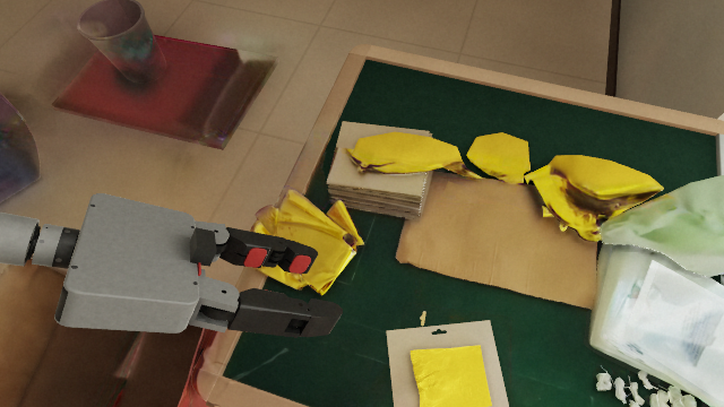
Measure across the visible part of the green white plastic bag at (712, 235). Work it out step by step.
Physical span ~ 18.8 cm
Edges: (708, 178), (715, 275)
Apparent span = sqrt((715 - 708)**2 + (275 - 178)**2) = 97 px
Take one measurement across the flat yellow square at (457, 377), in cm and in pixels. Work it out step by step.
Physical span ~ 12.0 cm
Edges: (417, 383), (485, 374)
Apparent span = sqrt((485 - 417)**2 + (383 - 374)**2) = 69 px
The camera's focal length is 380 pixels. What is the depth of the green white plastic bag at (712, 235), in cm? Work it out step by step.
Distance = focal length * physical span / apparent span = 380 * 18.8 / 97 = 73.6 cm
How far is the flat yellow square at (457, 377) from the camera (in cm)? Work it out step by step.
Distance = focal length * physical span / apparent span = 380 * 12.0 / 69 = 66.1 cm
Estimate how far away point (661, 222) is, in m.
0.726
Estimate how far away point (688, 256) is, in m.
0.714
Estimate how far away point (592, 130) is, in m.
0.914
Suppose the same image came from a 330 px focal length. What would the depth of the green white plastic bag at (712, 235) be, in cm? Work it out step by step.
Distance = focal length * physical span / apparent span = 330 * 18.8 / 97 = 64.0 cm
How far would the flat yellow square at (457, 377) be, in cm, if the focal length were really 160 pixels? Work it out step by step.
Distance = focal length * physical span / apparent span = 160 * 12.0 / 69 = 27.8 cm
